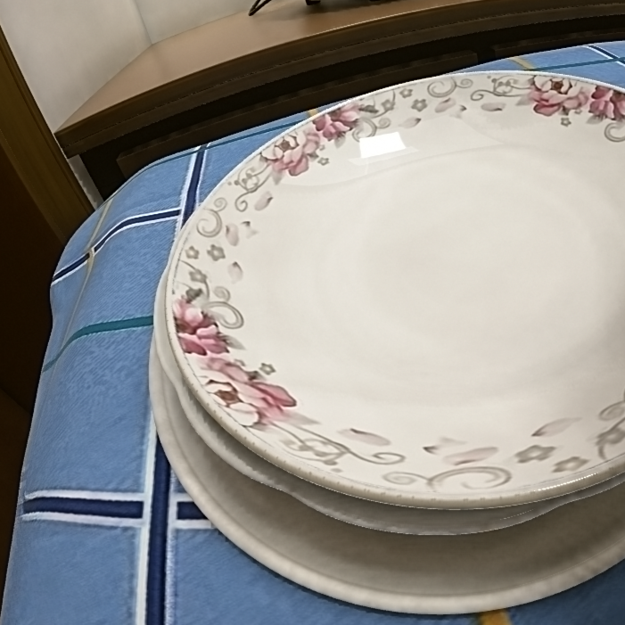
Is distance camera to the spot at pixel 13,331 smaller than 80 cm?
Yes.
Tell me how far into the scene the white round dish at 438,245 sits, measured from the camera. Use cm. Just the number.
13.6
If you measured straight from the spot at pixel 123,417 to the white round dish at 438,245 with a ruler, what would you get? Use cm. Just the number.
12.2
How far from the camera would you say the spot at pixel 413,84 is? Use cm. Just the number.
17.0
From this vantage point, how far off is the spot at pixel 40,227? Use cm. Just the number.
28.4
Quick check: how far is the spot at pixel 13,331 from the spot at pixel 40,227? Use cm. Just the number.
14.3
